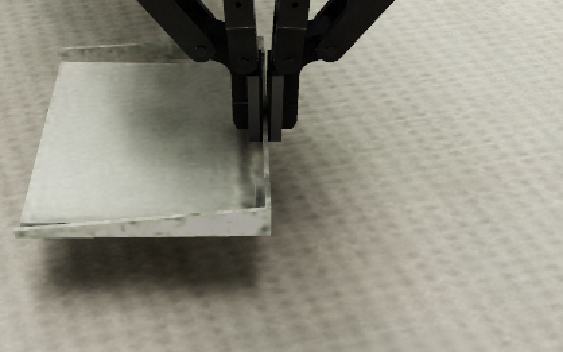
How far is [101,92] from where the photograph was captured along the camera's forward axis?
0.473 m

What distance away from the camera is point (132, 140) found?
0.442 meters

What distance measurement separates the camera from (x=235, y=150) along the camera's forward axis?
0.437m

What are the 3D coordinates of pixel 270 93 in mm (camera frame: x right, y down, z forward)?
(-5, -36, 423)

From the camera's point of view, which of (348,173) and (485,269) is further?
(348,173)

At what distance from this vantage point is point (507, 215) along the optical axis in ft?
1.577

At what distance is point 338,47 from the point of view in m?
0.409

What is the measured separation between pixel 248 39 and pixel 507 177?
0.176 m

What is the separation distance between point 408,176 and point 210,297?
134mm

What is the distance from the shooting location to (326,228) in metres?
0.470

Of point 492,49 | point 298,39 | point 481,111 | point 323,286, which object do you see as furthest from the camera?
point 492,49

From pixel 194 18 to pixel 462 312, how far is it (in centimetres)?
17.3

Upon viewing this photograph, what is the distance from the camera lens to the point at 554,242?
1.526 ft

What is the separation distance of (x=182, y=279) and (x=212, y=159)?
0.188ft

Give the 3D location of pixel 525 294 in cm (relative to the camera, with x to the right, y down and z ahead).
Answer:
(11.2, 5.4, 43.6)

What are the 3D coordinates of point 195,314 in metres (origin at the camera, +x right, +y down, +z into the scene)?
(-0.038, 0.061, 0.423)

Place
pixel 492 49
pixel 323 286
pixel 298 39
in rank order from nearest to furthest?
pixel 298 39 → pixel 323 286 → pixel 492 49

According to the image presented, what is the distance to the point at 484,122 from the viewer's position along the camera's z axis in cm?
54.6

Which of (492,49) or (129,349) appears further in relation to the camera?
(492,49)

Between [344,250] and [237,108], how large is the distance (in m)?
0.086

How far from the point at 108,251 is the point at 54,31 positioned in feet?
0.708

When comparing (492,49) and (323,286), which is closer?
(323,286)

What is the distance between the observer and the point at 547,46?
0.615 metres
